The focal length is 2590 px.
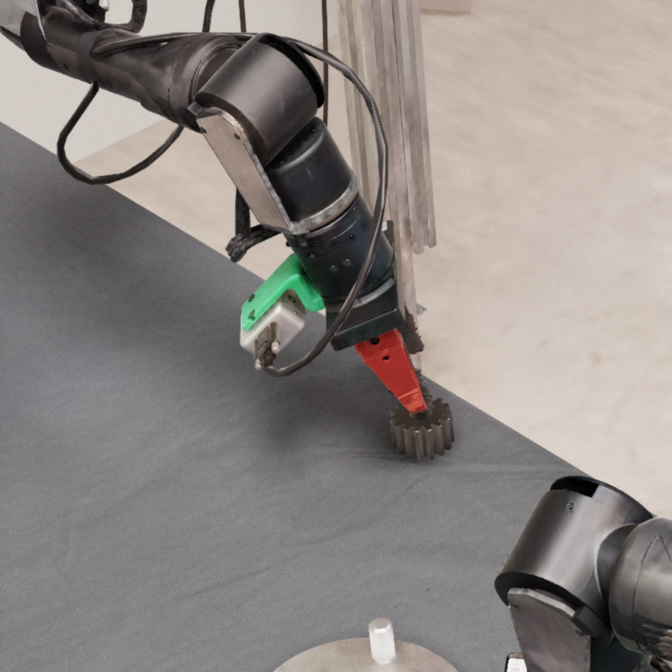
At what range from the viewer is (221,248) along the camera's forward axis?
367.9 centimetres

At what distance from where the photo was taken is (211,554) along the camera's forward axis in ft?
5.619

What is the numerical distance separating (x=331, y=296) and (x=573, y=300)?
1.826 meters

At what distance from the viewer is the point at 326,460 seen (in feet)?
5.851

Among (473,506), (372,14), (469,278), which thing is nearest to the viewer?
(473,506)

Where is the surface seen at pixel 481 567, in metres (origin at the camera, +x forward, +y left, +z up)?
(1.676, -0.094, -0.149)

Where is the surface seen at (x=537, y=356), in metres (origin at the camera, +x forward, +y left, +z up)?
(3.392, -0.264, -0.027)

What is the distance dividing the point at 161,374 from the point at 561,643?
2.299 ft

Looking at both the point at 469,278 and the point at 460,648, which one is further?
the point at 469,278

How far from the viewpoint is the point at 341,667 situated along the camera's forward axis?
159.9cm

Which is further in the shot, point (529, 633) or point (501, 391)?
point (501, 391)

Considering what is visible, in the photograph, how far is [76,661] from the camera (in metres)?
1.638

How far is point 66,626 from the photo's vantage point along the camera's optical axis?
1667 mm

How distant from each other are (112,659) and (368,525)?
0.655 feet

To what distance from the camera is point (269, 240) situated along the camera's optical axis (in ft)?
12.087

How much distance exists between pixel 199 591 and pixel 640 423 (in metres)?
1.641

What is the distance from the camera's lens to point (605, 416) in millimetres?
3273
